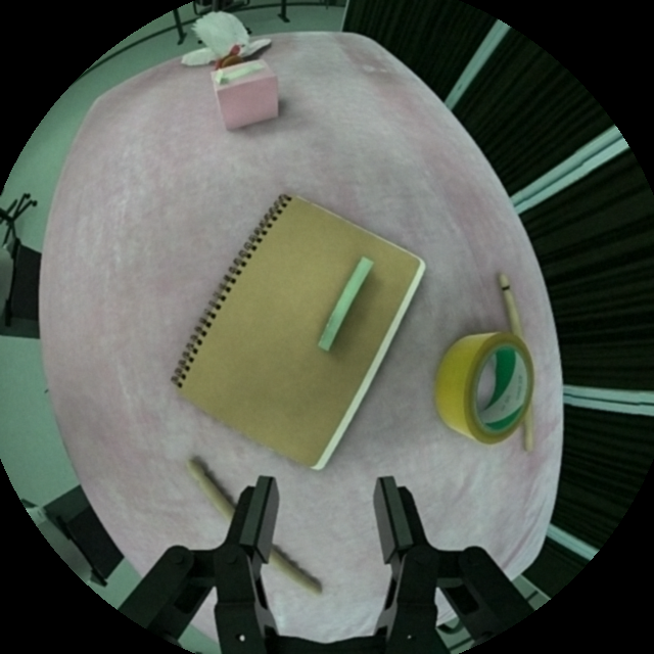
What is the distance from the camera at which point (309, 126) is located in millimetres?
228

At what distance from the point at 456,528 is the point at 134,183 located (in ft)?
1.958

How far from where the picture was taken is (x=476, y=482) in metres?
0.212

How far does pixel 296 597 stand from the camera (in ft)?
0.562

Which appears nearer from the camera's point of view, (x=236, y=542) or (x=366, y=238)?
(x=236, y=542)

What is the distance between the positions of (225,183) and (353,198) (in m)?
0.136

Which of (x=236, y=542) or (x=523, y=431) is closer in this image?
(x=236, y=542)

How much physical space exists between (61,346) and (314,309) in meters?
0.317

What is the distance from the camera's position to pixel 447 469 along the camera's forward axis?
8.24 inches

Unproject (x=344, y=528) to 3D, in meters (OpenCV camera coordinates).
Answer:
(0.019, 0.210, 0.191)

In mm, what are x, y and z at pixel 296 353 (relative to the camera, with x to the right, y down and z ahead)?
(-24, 21, 193)

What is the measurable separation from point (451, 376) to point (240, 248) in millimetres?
222

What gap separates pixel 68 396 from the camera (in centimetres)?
16.4

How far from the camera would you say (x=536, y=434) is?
0.229 meters

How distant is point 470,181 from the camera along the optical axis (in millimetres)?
249

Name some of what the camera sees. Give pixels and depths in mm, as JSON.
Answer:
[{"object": "pale green bar", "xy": [341, 312], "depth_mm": 177}, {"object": "wooden drumstick", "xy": [198, 473], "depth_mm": 170}, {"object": "brown spiral notebook", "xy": [282, 401], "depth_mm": 188}, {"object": "yellow tape roll", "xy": [454, 367], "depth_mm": 193}, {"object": "pink cube", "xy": [255, 89], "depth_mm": 169}]

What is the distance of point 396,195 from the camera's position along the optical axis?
230 mm

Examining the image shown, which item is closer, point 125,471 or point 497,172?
point 125,471
